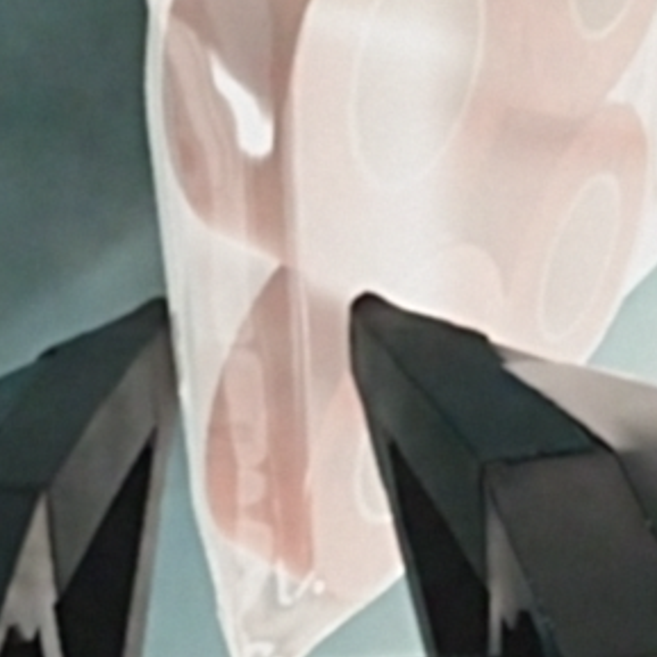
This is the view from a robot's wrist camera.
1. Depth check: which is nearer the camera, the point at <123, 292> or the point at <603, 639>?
the point at <603, 639>
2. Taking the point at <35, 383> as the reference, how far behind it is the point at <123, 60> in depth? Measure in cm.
5.2 cm
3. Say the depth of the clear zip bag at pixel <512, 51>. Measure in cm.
18.2 cm
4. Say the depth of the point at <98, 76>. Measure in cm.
17.5 cm
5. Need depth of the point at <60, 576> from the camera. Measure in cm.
10.0 cm
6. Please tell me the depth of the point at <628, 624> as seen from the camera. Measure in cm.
8.2 cm
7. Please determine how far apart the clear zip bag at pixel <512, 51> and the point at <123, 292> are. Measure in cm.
7.0 cm
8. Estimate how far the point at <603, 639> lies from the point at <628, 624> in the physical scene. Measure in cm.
0.2 cm
